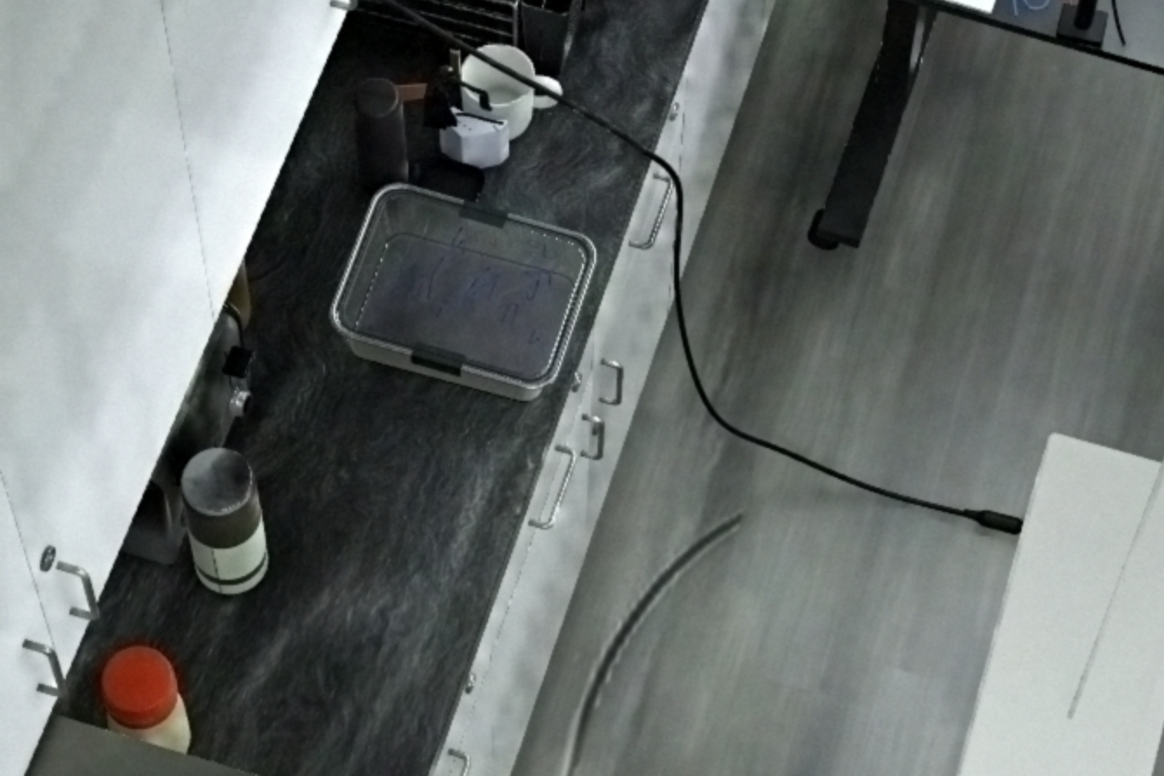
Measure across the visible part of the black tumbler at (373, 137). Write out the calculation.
Real size ≈ 5.8 cm
Opposite edges: (354, 139), (404, 135)
Apparent size = √((404 - 354)² + (139 - 135)²) = 50 px
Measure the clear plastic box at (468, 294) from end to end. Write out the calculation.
Real size ≈ 27.1 cm
Opposite edges: (347, 260), (574, 325)
Apparent size = √((574 - 347)² + (325 - 260)²) = 236 px
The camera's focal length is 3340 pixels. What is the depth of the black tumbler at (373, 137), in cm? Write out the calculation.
Distance = focal length · real size / apparent size = 3340 · 5.8 / 50 = 387.4 cm
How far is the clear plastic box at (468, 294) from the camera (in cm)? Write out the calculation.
Distance = focal length · real size / apparent size = 3340 · 27.1 / 236 = 383.5 cm
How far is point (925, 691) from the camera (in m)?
4.594
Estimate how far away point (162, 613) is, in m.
3.681
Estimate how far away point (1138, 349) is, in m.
4.879
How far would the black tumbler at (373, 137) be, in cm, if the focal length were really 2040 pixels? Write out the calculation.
Distance = focal length · real size / apparent size = 2040 · 5.8 / 50 = 236.6 cm
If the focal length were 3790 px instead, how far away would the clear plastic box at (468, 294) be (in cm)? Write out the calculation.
Distance = focal length · real size / apparent size = 3790 · 27.1 / 236 = 435.2 cm
